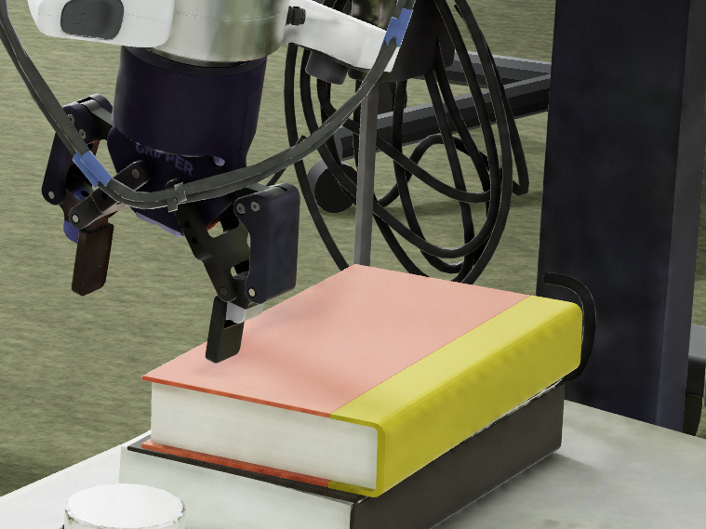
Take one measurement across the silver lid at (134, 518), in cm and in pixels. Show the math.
Actual span ~ 6.3 cm
Edges: (64, 518), (185, 518)
Span in the image = 185 - 64 = 121 px
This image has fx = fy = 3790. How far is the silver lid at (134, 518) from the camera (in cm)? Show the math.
Distance = focal length * actual span / span in the image = 3790 * 6.3 / 121 = 197.3 cm
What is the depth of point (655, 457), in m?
2.256
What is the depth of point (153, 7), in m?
1.875
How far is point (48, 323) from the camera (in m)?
3.740
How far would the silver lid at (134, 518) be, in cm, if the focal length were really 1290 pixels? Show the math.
Distance = focal length * actual span / span in the image = 1290 * 6.3 / 121 = 67.2 cm
